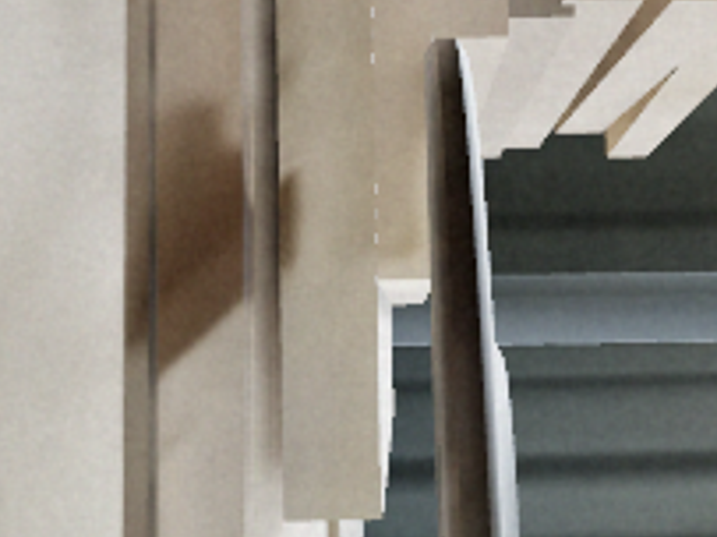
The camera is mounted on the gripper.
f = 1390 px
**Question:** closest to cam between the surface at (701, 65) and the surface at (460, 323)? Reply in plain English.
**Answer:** From the camera's viewpoint, the closer of the surface at (701, 65) and the surface at (460, 323) is the surface at (460, 323).

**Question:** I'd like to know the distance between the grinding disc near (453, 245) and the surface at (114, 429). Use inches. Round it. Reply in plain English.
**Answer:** A string stretched from the grinding disc near (453, 245) to the surface at (114, 429) would measure 5 inches.

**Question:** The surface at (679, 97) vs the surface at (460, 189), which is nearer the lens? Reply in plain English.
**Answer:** Weighing the surface at (679, 97) against the surface at (460, 189) for camera distance, the nearer is the surface at (460, 189).

